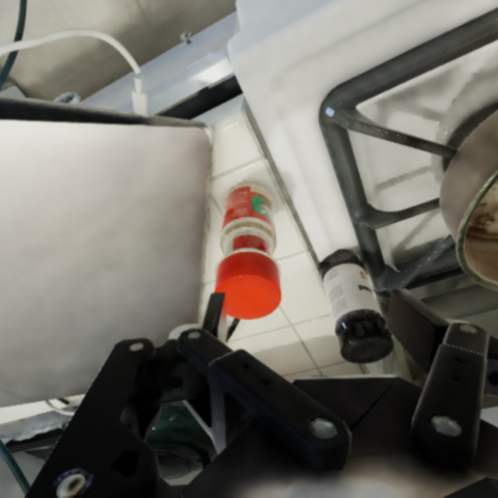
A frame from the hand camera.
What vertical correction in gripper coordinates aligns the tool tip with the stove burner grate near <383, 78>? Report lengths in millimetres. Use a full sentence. The up/down move of the end effector in its own frame that lines it up with the stove burner grate near <383, 78> is 123 millimetres up.
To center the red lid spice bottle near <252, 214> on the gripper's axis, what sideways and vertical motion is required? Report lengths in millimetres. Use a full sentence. The sideways and vertical offset from the gripper's axis to the red lid spice bottle near <252, 214> is 25 millimetres to the left and 29 millimetres up.
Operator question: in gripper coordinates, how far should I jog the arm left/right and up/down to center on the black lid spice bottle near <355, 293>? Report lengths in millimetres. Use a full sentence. The in-plane displacement from the gripper axis to the black lid spice bottle near <355, 293> amounts to 69 millimetres to the right and 48 millimetres down.
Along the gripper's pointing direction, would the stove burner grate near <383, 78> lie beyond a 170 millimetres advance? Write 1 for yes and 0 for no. 0
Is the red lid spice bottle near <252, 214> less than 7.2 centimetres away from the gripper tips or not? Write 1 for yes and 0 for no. 0
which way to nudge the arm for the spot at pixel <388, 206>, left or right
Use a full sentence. The spot at pixel <388, 206> is positioned to the gripper's right.
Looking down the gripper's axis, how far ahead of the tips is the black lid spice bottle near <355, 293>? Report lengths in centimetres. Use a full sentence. The fingertips would come level with the black lid spice bottle near <355, 293> after a forward move of 11.9 centimetres.
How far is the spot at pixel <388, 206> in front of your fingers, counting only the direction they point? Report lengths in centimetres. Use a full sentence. Ignoring sideways offset, the spot at pixel <388, 206> is ahead of the fingertips along the gripper's axis by 18.6 centimetres.
